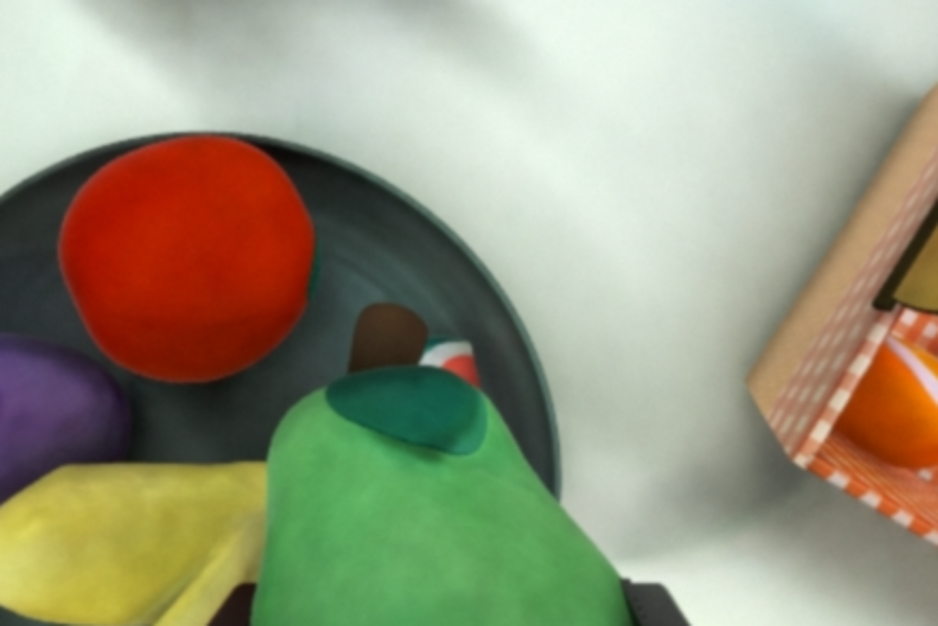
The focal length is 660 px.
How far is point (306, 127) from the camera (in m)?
0.265
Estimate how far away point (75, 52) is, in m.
0.260
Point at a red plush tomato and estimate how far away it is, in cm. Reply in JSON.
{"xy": [148, 280], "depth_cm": 18.5}
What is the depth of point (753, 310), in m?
0.275
